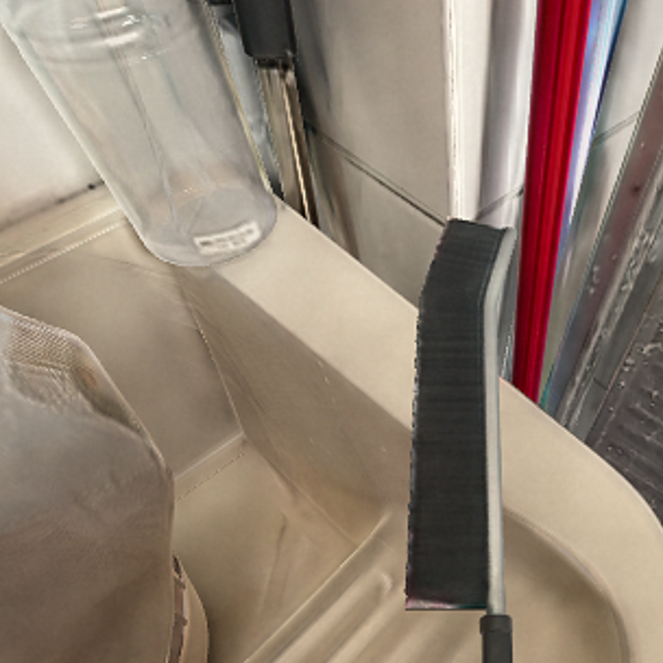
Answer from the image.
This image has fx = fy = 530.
Along the viewing direction, how far away is pixel column 633, row 400?
15.4 inches

Range to the clear spray bottle seen at column 112, row 31?
10.2 inches

Estimate the true distance between pixel column 633, row 400 and the clear spray bottle seen at column 112, row 31.
15.1 inches

What's the spatial distance between pixel column 559, row 395 and pixel column 450, row 330?
11.9 inches

Depth to pixel column 570, row 334, please.
14.6 inches

